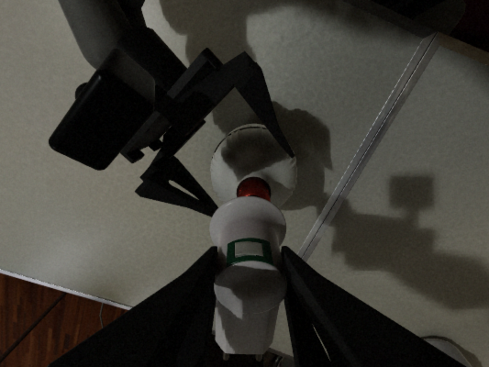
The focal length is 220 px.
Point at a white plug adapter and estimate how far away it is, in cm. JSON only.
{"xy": [237, 241], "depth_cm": 10.1}
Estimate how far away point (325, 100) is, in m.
0.288
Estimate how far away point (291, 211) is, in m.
0.351
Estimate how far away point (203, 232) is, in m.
0.373
